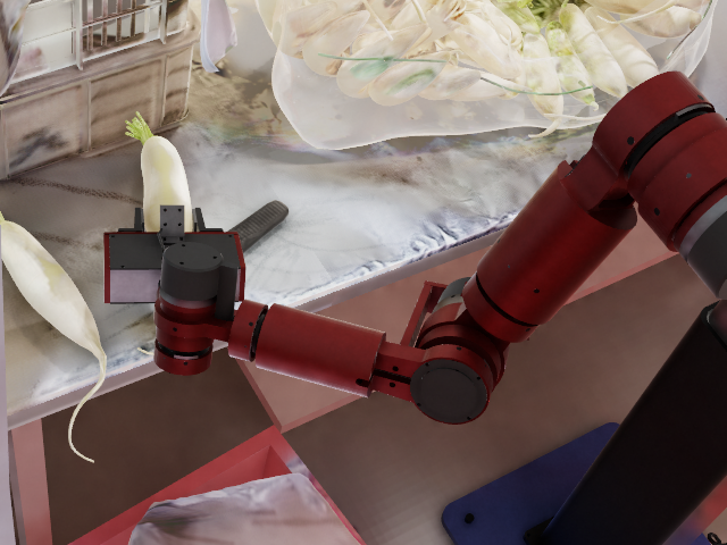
| range point x=69, y=23 to the plastic bags seen at x=220, y=17 | 0.5 feet |
| the black utility knife seen at x=248, y=229 distance to camera | 5.0 feet |
| the plastic bags seen at x=220, y=17 z distance from camera | 4.5 feet |
| point x=696, y=100 camera range | 3.3 feet |
